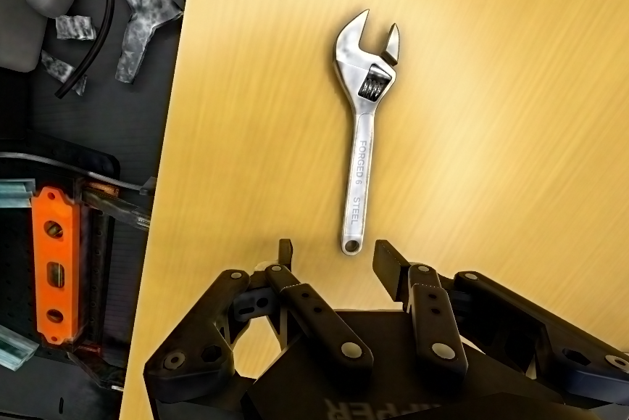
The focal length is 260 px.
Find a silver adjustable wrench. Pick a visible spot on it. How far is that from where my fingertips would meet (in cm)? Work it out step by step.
Where the fingertips would meet: pixel (331, 250), depth ≈ 17.1 cm
Silver adjustable wrench: pixel (349, 77), depth ≈ 15.1 cm
Ahead = object depth − fingertip depth = 15.1 − 17.1 = -2.0 cm
Right of the fingertips ≈ 0.7 cm
Down from the fingertips ≈ -10.3 cm
Straight-line distance = √(ahead² + right² + down²) = √((-2.0)² + 0.7² + (-10.3)²) = 10.5 cm
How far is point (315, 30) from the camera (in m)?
0.152
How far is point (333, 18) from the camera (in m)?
0.150
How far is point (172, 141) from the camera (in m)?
0.172
